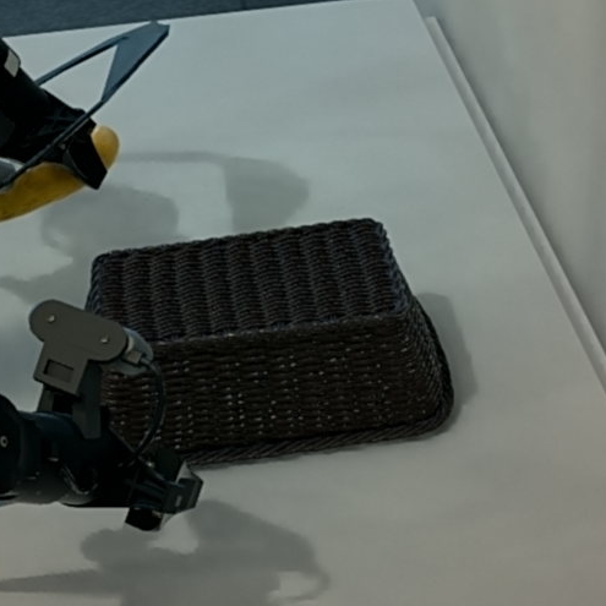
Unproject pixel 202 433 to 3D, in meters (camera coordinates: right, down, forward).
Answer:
(-0.076, 0.099, 1.279)

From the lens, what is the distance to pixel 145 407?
1.266 m

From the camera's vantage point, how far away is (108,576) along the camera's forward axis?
3.921ft

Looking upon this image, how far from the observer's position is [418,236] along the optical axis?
1.531m

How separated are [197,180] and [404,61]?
0.313 m

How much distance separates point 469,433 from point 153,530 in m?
0.301

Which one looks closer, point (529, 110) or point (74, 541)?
point (74, 541)

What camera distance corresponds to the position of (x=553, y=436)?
1.298 meters

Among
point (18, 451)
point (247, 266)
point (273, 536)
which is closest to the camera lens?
point (18, 451)

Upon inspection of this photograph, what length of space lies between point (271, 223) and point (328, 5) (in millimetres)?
463

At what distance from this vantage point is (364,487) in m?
1.259

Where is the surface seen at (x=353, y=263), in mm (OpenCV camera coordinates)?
(40, -31, 1337)

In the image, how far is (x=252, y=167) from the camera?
164.5 centimetres

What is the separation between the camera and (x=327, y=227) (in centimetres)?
138.1

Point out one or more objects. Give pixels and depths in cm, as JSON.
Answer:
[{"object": "dark brown woven basket", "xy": [261, 326], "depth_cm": 127.3}]

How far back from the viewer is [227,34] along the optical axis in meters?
1.883

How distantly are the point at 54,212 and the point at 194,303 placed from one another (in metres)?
0.339

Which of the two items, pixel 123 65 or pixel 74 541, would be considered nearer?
pixel 74 541
